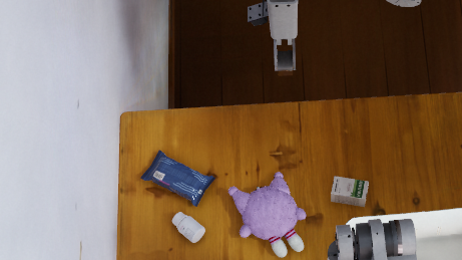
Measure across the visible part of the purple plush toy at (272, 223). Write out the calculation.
True size ~ 12.8 cm
Opposite edges: (260, 186), (283, 256)
Size in pixels = sqrt((283 - 260)**2 + (256 - 186)**2) = 74 px
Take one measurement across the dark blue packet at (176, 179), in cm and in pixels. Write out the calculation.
True size ~ 5.2 cm
Opposite edges: (171, 190), (184, 164)
Size in pixels = sqrt((184 - 171)**2 + (190 - 164)**2) = 29 px
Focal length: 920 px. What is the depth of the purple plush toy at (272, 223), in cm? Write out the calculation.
Depth = focal length * true size / size in pixels = 920 * 12.8 / 74 = 159.1 cm
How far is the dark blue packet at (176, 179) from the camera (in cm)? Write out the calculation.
Depth = focal length * true size / size in pixels = 920 * 5.2 / 29 = 165.0 cm
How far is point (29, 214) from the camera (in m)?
1.093
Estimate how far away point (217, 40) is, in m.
2.505
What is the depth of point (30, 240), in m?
1.091
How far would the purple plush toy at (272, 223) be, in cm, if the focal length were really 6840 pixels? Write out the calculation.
Depth = focal length * true size / size in pixels = 6840 * 12.8 / 74 = 1183.1 cm
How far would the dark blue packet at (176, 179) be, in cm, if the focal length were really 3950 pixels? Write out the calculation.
Depth = focal length * true size / size in pixels = 3950 * 5.2 / 29 = 708.3 cm
